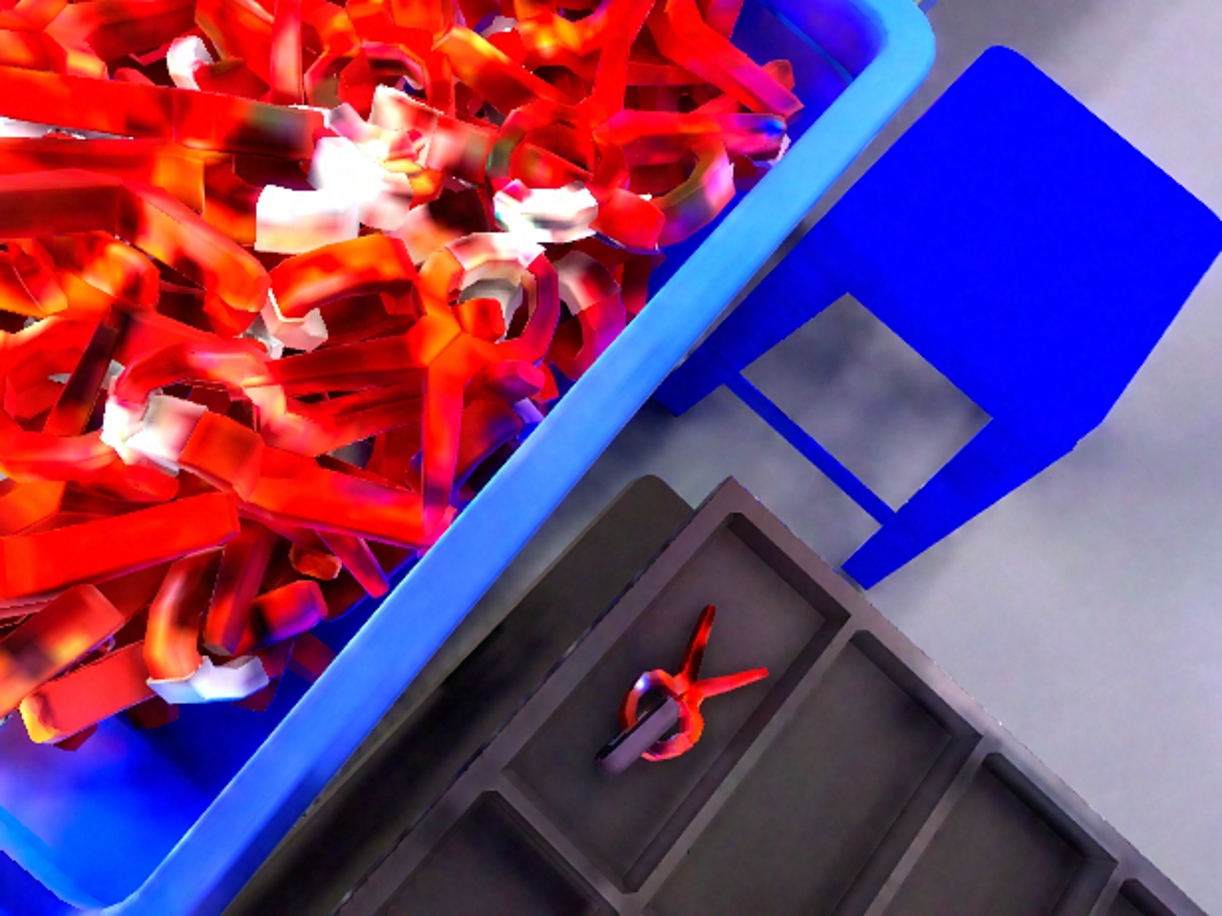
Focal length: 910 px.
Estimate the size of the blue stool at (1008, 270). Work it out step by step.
Real span ≈ 42.0 cm
Edges: (819, 468), (1130, 143)
Span in pixels = √((1130 - 819)² + (468 - 143)²) = 450 px
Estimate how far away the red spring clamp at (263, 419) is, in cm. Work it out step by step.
Real span ≈ 3.1 cm
Edges: (252, 346), (273, 478)
Span in pixels = √((273 - 252)² + (478 - 346)²) = 134 px
Distance from the camera = focal length × real span / span in pixels = 910 × 3.1 / 134 = 21.1 cm
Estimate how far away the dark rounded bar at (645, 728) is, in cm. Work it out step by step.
Real span ≈ 4.9 cm
Edges: (600, 770), (675, 701)
Span in pixels = √((675 - 600)² + (770 - 701)²) = 102 px
Distance from the camera = focal length × real span / span in pixels = 910 × 4.9 / 102 = 43.7 cm
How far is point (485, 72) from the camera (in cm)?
24.0
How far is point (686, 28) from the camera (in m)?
0.266
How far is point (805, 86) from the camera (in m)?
0.299
